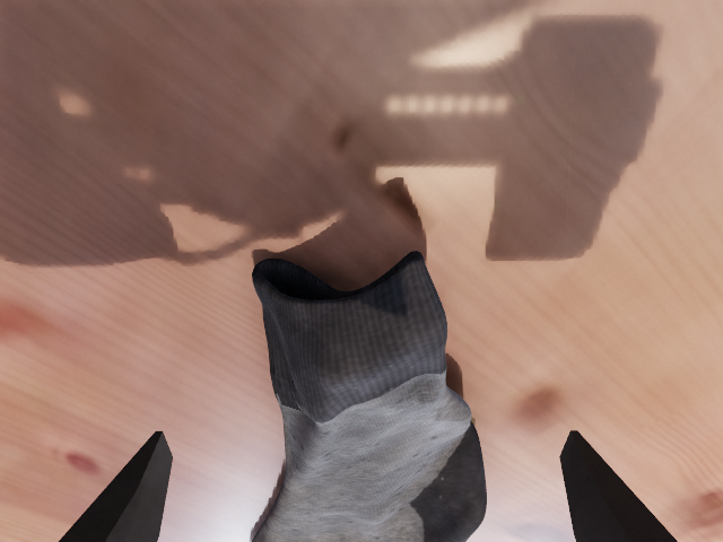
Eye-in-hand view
Which one is more distant from the lens: the spot at pixel (329, 439) or the spot at pixel (533, 27)?

the spot at pixel (329, 439)

Camera distance of the spot at pixel (45, 367)?

7.3 inches

What's the range from the camera to the spot at pixel (29, 251)?

6.0 inches

